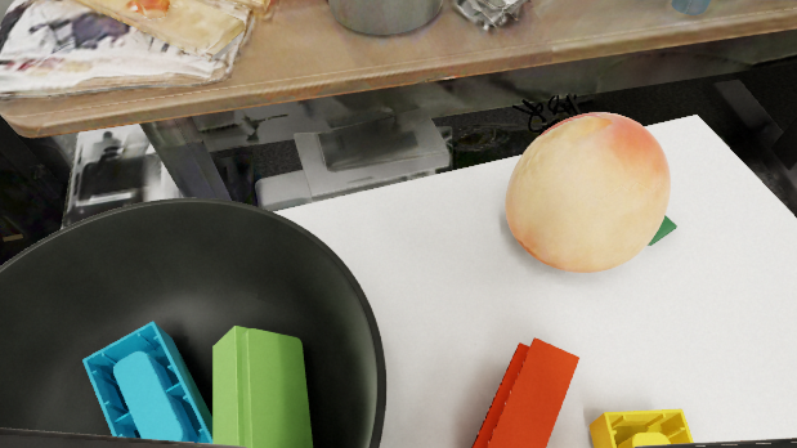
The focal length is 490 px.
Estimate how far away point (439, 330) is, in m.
0.24
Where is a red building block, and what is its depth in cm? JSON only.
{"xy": [537, 407], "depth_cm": 18.9}
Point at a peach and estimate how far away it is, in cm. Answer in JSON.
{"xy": [603, 222], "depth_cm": 20.5}
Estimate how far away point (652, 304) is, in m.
0.24
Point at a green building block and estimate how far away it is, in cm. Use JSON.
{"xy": [256, 385], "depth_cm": 18.4}
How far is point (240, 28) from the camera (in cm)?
46.0
